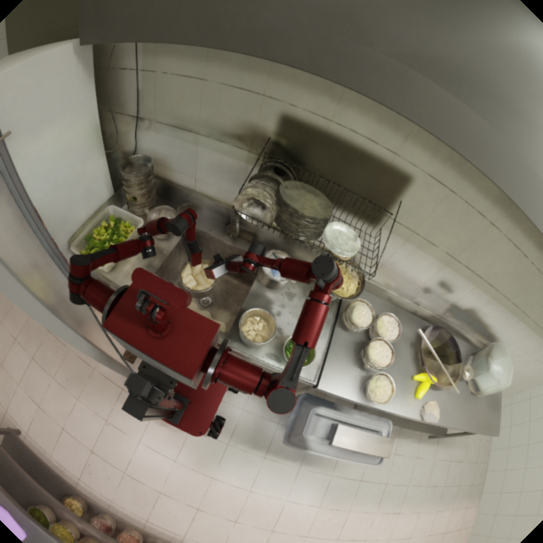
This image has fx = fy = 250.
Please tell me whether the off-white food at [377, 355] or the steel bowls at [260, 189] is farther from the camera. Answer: the off-white food
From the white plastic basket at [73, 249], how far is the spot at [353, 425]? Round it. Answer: 188 cm
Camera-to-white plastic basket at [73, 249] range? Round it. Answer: 111 cm
